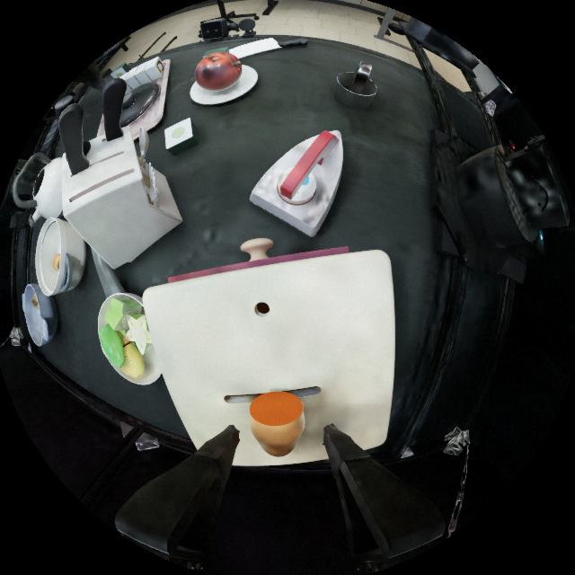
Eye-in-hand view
1. How far is the red toy apple at pixel [216, 75] to the pink tray at pixel [154, 116]?
about 12.3 centimeters
2. Looking at this photo, is the white wedge-shaped appliance at pixel [315, 167] or the spot at pixel [365, 411] farther from where the picture was taken?
the white wedge-shaped appliance at pixel [315, 167]
3. The pink tray at pixel [154, 116] or the white round pot at pixel [70, 264], which one's closer?
the white round pot
